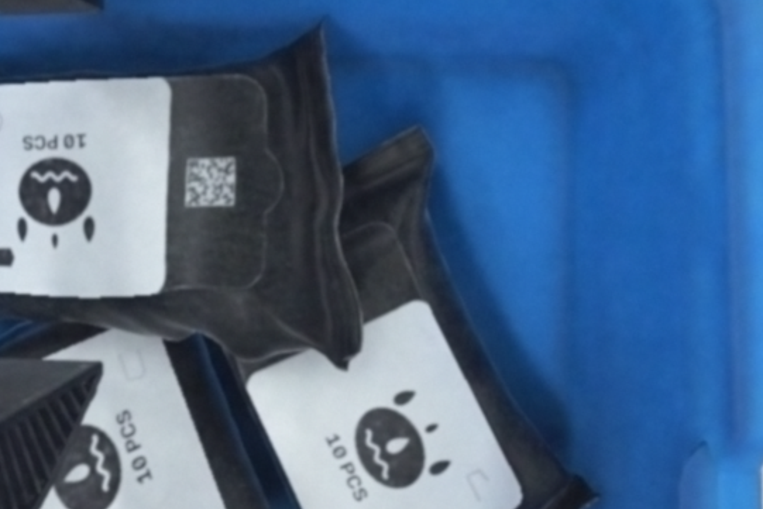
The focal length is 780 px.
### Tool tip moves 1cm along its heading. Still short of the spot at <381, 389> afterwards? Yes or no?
Yes

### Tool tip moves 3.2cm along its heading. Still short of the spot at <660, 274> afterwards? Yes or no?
No

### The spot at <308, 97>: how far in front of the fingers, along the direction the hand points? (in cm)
Along where the gripper points, the separation between its tips and the spot at <308, 97> is 1.4cm.

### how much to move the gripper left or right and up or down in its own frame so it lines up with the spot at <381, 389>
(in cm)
The sideways and vertical offset from the gripper's axis to the spot at <381, 389> is 7.3cm to the right and 5.4cm down.

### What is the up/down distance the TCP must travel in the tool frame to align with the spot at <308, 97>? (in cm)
The gripper's vertical error to the spot at <308, 97>, expressed in its own frame, is 2.2cm up.

